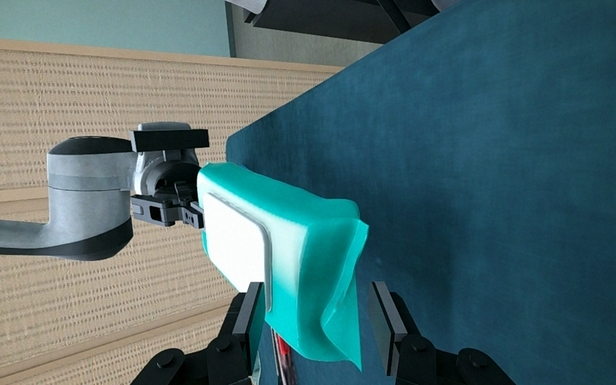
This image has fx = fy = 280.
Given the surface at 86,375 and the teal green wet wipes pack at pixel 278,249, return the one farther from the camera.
The surface at 86,375 sits farther back.

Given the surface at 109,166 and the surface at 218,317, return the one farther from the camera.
The surface at 218,317 sits farther back.

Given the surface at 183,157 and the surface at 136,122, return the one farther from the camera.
The surface at 136,122 sits farther back.

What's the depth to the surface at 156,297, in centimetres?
I'd estimate 108.0 cm.

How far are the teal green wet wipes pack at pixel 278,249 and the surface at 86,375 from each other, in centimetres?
About 130.0 cm, straight-line.

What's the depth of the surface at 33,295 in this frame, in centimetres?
92.6 cm from the camera.

